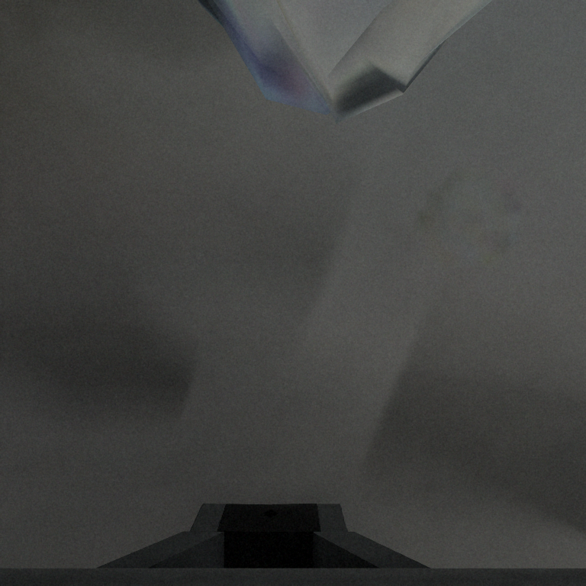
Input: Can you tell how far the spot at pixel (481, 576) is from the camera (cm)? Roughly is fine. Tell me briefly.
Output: 6 centimeters, roughly.
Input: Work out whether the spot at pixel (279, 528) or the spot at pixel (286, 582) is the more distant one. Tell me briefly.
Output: It's the spot at pixel (279, 528).
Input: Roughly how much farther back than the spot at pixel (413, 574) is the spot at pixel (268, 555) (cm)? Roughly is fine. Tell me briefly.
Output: Close to 3 centimeters.
